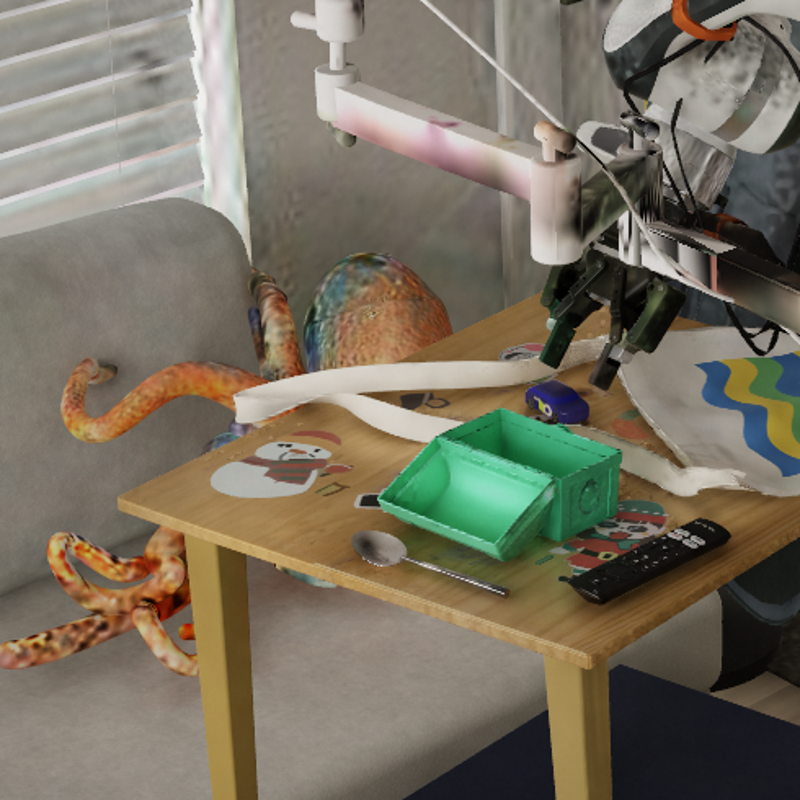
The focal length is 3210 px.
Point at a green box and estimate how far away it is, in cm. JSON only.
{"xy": [502, 477], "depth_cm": 261.5}
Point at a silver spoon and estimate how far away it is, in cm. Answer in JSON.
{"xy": [377, 549], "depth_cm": 258.3}
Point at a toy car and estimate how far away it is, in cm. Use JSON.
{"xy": [539, 395], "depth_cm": 283.5}
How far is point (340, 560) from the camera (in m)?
2.57
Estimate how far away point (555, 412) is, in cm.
281.6
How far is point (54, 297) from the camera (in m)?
3.63
